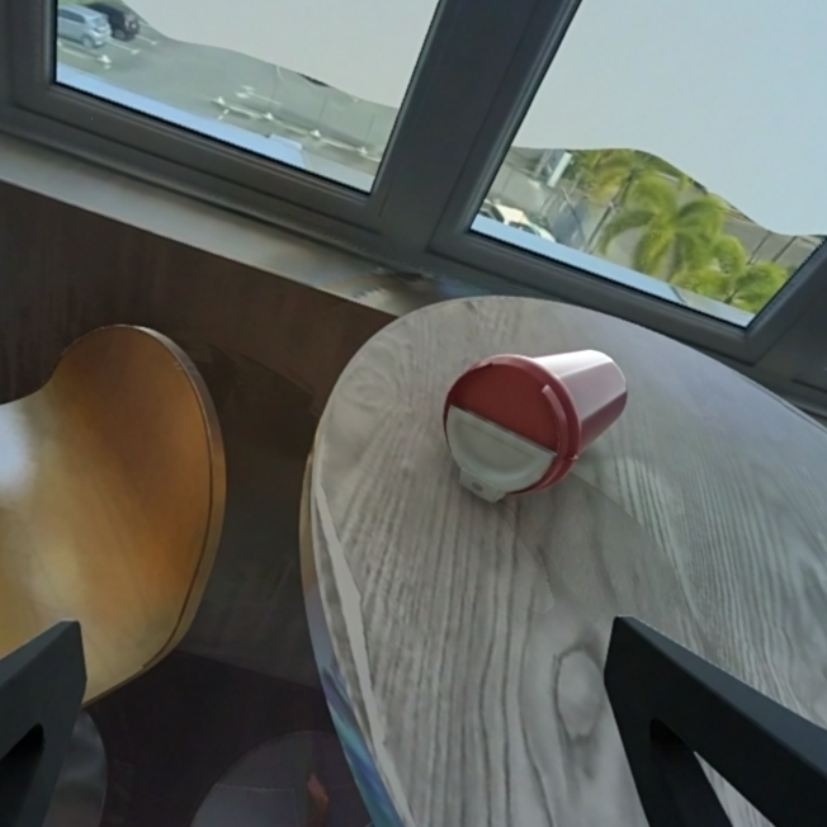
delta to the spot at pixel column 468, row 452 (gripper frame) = 8.0 cm to the right, 10.3 cm down, 26.4 cm forward
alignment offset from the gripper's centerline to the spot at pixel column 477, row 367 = 8.3 cm to the right, 4.7 cm down
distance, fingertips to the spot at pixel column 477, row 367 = 28.5 cm
